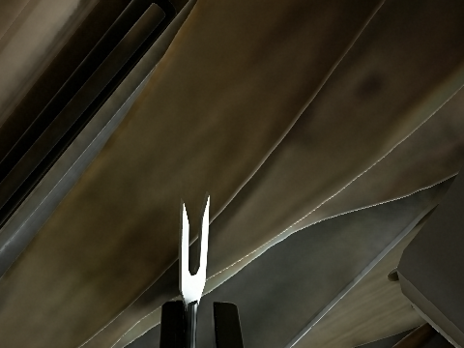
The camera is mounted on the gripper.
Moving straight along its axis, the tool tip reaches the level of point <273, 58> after 0.4 inches.
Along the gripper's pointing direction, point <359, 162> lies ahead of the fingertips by 0.6 inches.
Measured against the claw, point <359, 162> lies right.
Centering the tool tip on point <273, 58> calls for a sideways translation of 0.5 inches to the right.
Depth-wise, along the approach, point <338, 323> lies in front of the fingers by 0.9 inches.
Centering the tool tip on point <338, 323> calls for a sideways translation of 2.2 inches to the right.
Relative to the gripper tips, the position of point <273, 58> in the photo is higher.
